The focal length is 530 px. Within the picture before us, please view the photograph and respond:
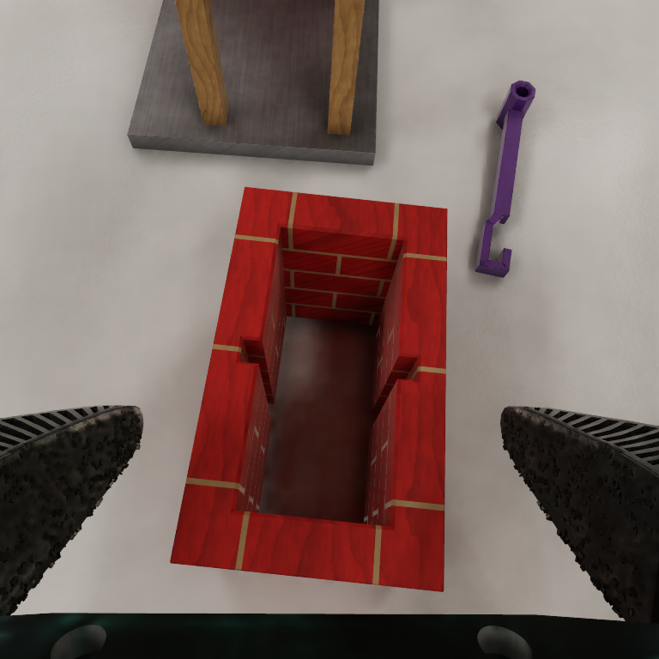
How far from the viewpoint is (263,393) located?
0.606 ft

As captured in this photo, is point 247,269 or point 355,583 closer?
point 247,269

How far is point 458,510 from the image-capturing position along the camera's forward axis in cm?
21.9

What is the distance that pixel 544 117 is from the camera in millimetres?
307

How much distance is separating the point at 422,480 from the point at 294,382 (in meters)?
0.10

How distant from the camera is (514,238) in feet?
0.90

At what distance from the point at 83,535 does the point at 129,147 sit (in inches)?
7.70

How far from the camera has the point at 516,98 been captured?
0.28 meters

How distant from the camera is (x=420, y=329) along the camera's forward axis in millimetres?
167

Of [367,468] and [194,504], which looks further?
[367,468]

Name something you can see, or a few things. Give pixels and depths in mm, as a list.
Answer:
- purple hooked bar [520, 102]: 281 mm

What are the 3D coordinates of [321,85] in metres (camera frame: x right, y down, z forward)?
(-0.005, -0.136, 0.295)

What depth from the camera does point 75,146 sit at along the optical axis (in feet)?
0.93

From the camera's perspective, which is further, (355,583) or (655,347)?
(655,347)

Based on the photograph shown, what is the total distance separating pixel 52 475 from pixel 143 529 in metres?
0.12

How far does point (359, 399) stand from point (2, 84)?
10.56 inches

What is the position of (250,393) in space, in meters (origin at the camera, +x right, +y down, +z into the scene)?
(-0.023, 0.019, 0.157)

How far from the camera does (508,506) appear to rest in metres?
0.22
